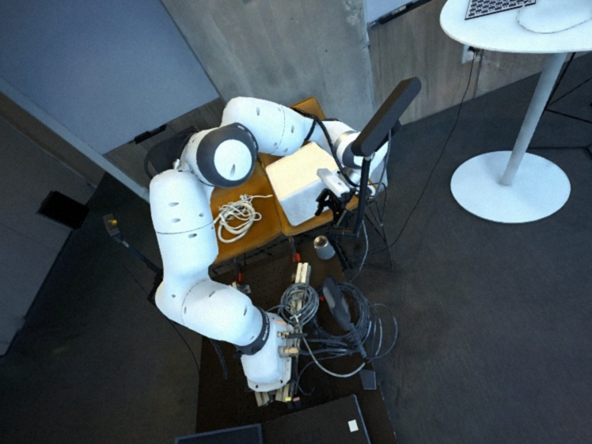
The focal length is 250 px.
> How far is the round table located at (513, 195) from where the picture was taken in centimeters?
155.6 cm
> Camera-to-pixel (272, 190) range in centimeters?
131.6 cm
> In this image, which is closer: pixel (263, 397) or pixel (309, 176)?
pixel (263, 397)
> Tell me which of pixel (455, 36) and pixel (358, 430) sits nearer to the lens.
pixel (358, 430)
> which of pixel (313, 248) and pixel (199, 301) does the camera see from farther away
pixel (313, 248)
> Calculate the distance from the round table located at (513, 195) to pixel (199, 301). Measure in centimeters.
188.3 cm
